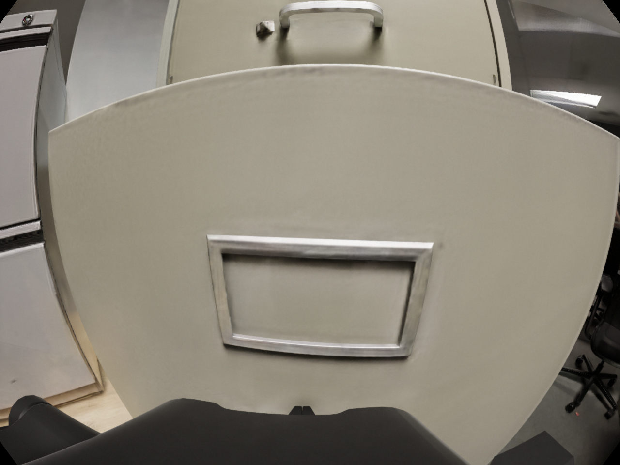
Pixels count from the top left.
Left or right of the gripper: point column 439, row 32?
right

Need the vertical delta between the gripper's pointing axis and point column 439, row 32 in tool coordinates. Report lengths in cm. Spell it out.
up by twenty-nine centimetres

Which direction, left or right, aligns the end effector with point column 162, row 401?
left

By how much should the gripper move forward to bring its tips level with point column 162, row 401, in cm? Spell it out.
two centimetres

